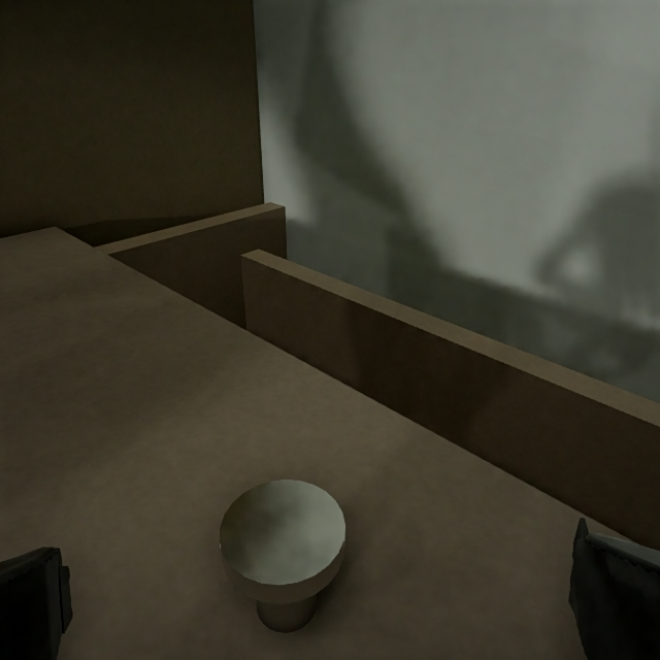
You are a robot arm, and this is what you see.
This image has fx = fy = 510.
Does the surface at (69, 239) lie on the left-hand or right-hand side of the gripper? left
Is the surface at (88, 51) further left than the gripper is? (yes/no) yes
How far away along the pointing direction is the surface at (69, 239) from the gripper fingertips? 215 millimetres
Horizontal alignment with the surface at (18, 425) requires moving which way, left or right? left
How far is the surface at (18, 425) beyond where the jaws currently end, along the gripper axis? 70 millimetres
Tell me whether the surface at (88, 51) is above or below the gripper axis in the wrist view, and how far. up 156 millimetres
